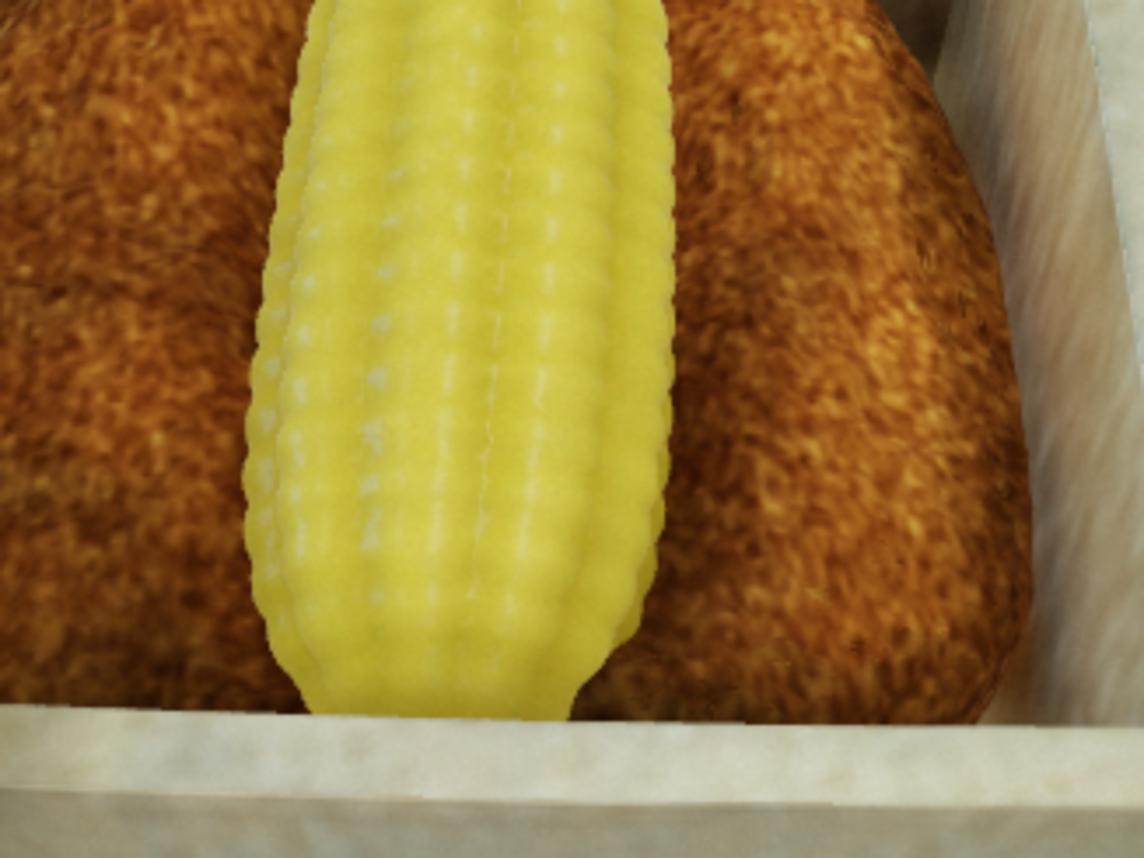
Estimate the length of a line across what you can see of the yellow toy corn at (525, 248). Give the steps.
True size ≈ 3.3 cm
Edges: (269, 239), (670, 254)
Apparent size = √((670 − 269)² + (254 − 239)²) = 401 px
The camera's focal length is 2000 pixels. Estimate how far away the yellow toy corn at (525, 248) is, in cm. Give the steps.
Depth = focal length × true size ÷ apparent size = 2000 × 3.3 ÷ 401 = 16.5 cm
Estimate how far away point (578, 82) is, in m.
0.161
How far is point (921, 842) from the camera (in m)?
0.134
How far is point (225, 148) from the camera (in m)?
0.184
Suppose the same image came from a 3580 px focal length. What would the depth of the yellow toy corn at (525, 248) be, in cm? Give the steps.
Depth = focal length × true size ÷ apparent size = 3580 × 3.3 ÷ 401 = 29.5 cm
